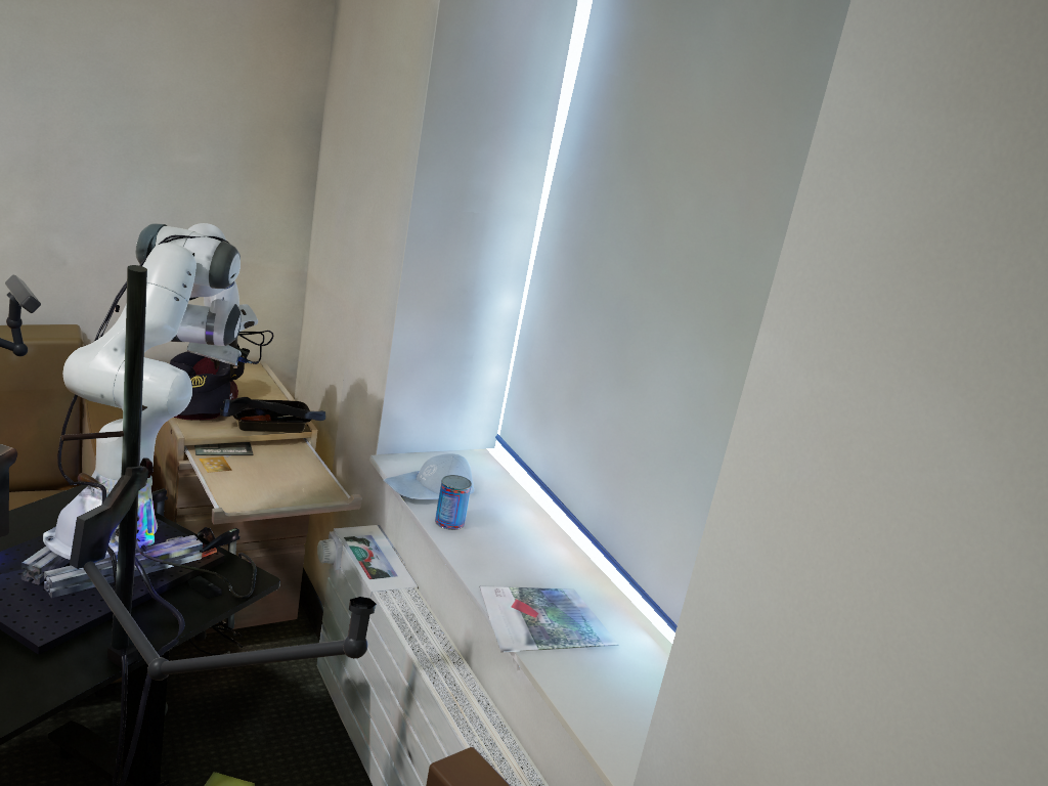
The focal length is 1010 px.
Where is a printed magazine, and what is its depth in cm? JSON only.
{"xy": [549, 611], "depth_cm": 219.2}
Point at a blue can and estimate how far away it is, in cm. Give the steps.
Position in the image: (453, 500)
Opposite edges: (448, 530), (457, 475)
Size in pixels = sqrt((457 - 448)^2 + (530 - 475)^2) = 56 px
True size: about 13.5 cm
Depth = focal length * true size / size in pixels = 1010 * 13.5 / 56 = 243.5 cm
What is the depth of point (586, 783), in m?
1.845
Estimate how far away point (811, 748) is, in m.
1.347
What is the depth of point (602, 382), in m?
2.407
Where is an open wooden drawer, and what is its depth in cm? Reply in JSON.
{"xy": [238, 496], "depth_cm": 258.2}
